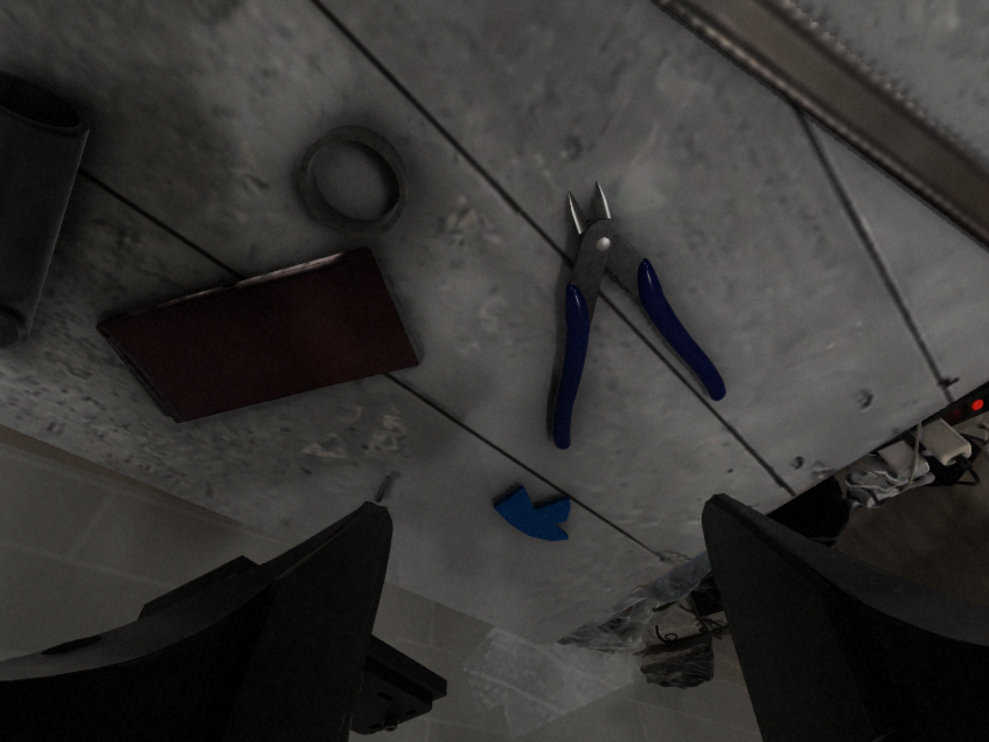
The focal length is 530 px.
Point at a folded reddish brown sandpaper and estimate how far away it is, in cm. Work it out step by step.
Position in the image: (325, 314)
Opposite edges: (135, 377), (394, 304)
Size in the image = √((394 - 135)² + (377 - 304)²) = 269 px
True size ≈ 10.7 cm
Distance = focal length · true size / size in the image = 530 · 10.7 / 269 = 21.1 cm
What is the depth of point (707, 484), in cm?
30.6
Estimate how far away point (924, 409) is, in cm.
29.0
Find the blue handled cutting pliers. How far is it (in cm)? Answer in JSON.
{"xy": [590, 254], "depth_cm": 20.1}
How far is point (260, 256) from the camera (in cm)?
19.5
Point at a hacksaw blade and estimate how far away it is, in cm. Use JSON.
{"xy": [784, 35], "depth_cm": 17.1}
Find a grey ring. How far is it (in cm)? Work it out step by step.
Position in the image: (392, 155)
Opposite edges: (317, 219), (392, 144)
Size in the image = √((392 - 317)² + (219 - 144)²) = 106 px
True size ≈ 3.5 cm
Distance = focal length · true size / size in the image = 530 · 3.5 / 106 = 17.5 cm
